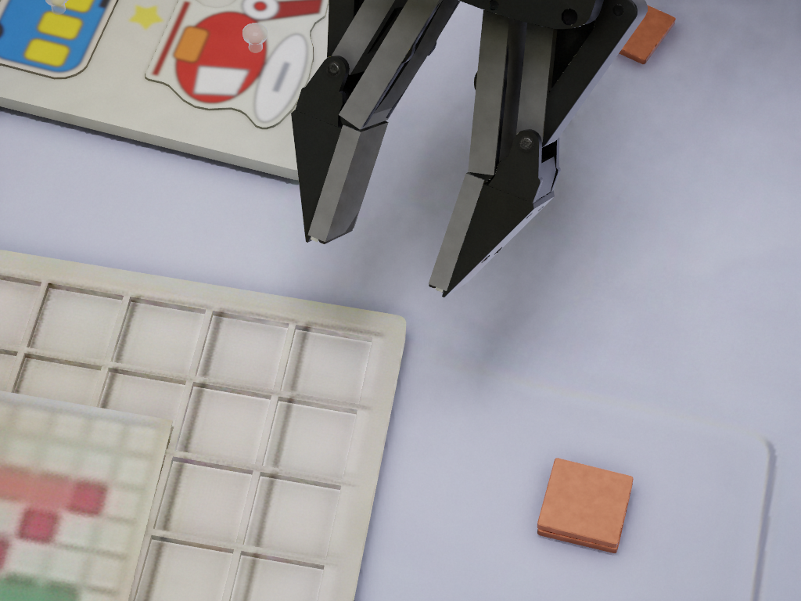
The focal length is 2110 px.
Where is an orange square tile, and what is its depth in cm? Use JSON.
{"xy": [574, 489], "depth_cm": 66.7}
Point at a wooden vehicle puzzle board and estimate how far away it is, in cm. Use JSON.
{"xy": [128, 41], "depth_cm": 77.1}
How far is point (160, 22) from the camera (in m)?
0.777
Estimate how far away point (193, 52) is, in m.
0.768
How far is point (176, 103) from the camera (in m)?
0.754
